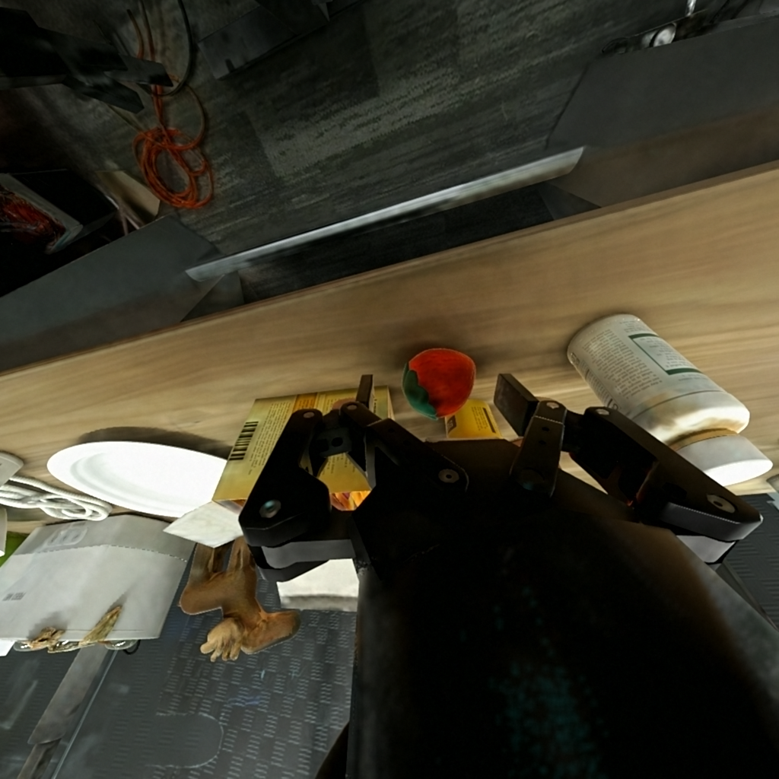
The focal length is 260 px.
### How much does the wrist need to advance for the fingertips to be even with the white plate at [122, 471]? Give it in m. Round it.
Around 0.07 m

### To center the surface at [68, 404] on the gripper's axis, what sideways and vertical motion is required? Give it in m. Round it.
0.29 m left / 0.03 m down

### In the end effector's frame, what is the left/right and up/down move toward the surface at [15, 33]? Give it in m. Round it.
0.31 m left / 0.22 m up

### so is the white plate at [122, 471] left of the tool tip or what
Yes

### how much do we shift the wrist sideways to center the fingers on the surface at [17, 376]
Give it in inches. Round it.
12 in left

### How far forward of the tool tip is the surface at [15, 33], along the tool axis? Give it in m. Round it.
Around 0.14 m

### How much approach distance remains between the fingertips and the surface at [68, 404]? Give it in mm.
Around 33 mm

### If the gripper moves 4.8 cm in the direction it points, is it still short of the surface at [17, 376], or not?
No

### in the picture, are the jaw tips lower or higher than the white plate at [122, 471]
Higher

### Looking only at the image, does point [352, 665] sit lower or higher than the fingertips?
Lower

